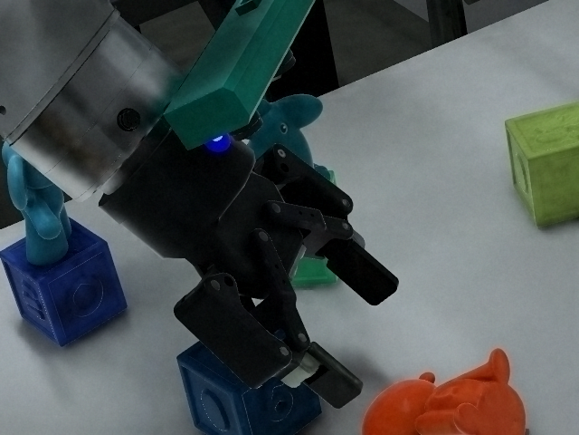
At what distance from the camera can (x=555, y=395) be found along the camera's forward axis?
863 mm

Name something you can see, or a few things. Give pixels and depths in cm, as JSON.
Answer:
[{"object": "blue cube", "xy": [59, 289], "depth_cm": 97.6}]

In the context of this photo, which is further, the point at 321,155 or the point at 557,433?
the point at 321,155

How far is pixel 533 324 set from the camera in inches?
36.18

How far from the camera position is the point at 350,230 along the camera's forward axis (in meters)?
0.857

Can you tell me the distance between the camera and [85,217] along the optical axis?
1.121 metres

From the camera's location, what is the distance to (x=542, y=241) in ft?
3.240

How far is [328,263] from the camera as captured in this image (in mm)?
865

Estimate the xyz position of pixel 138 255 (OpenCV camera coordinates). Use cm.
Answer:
(-10.4, 2.6, 106.6)

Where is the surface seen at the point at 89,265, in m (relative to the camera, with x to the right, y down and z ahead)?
(-0.128, 0.031, 0.984)

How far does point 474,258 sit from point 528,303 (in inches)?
2.42

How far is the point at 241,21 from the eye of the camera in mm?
772

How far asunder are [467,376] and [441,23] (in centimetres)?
53.1

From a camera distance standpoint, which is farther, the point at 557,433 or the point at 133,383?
the point at 133,383

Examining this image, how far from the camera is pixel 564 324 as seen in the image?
2.997ft

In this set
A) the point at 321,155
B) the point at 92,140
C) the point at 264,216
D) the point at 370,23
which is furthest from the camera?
the point at 370,23

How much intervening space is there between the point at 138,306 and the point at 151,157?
10.47 inches

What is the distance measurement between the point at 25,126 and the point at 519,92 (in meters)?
0.498
